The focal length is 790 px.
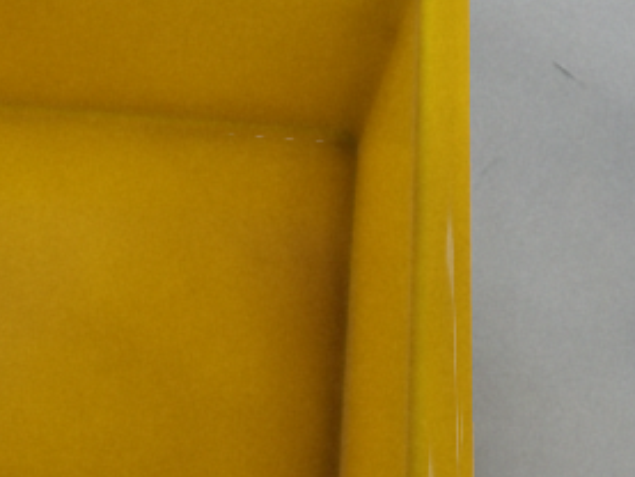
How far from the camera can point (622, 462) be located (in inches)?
7.46

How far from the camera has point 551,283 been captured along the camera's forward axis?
0.693ft

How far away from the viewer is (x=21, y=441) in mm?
182

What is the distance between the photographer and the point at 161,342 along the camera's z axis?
19.6 cm

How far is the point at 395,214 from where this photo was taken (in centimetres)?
16.0

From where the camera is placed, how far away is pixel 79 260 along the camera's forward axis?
0.674 feet

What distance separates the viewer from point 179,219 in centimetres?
21.3

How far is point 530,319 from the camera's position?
0.676 ft
